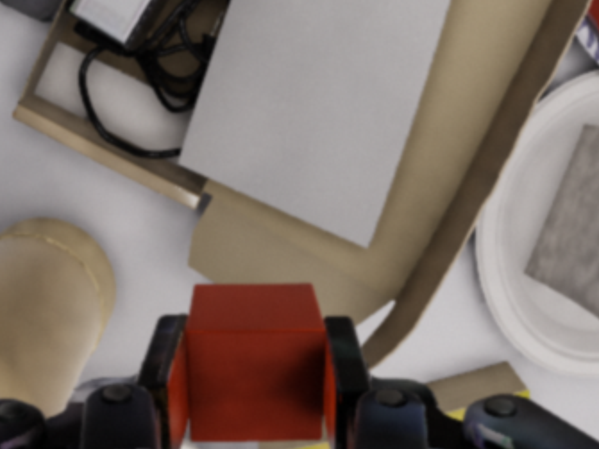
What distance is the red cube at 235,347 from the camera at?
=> 14.2 centimeters
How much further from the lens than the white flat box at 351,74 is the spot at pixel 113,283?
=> 7.1 centimeters
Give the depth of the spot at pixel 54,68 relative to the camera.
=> 38.8 centimeters
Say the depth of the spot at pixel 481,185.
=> 32.7 centimeters
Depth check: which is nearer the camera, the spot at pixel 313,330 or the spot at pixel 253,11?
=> the spot at pixel 313,330
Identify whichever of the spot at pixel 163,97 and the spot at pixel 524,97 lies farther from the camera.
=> the spot at pixel 163,97
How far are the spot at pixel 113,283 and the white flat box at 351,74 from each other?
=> 20.1 centimeters
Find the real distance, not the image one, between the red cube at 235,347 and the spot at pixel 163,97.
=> 28.1 centimeters
